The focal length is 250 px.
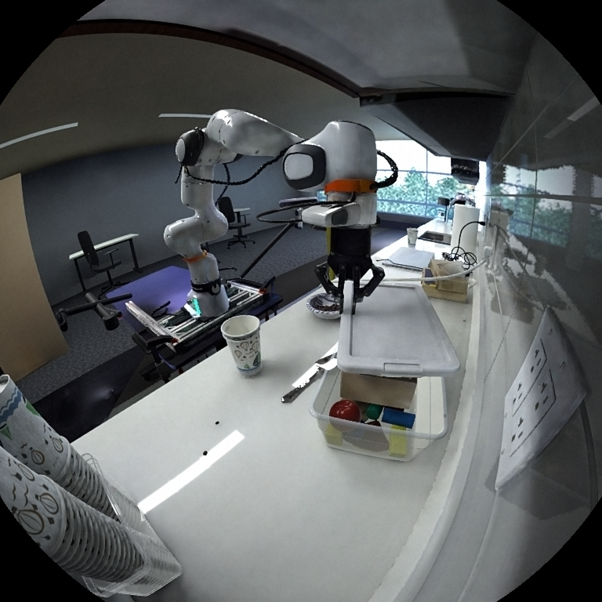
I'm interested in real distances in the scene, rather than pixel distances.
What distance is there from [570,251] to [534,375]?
0.345 ft

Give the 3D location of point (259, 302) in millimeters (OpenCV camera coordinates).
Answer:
(-186, 9, 1089)

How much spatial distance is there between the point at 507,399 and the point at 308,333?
56.5cm

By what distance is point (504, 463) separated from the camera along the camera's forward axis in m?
0.118

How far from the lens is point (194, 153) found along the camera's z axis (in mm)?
532

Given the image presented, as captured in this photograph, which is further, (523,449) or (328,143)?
(328,143)

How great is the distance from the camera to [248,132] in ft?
1.482

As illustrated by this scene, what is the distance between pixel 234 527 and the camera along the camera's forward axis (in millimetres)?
243

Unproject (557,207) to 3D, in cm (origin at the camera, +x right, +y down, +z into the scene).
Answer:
(24.2, -8.8, 13.0)

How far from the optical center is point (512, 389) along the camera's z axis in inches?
6.95

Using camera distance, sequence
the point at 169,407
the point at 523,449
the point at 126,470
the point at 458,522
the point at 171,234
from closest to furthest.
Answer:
1. the point at 523,449
2. the point at 458,522
3. the point at 126,470
4. the point at 169,407
5. the point at 171,234

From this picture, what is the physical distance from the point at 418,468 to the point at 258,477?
10.45 inches

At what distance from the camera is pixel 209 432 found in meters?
0.409

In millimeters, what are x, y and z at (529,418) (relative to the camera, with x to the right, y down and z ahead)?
(169, 87, 112)

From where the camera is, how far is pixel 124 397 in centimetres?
148.6

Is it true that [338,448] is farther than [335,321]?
No

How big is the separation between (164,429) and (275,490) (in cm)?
26.1

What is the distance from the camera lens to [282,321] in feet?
2.550

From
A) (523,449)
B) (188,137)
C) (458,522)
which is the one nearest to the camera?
(523,449)

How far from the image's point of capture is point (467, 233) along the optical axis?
1258 mm

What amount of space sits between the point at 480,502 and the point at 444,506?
2.73 inches

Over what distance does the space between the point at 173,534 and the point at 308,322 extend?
2.149ft

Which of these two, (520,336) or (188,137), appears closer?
(520,336)
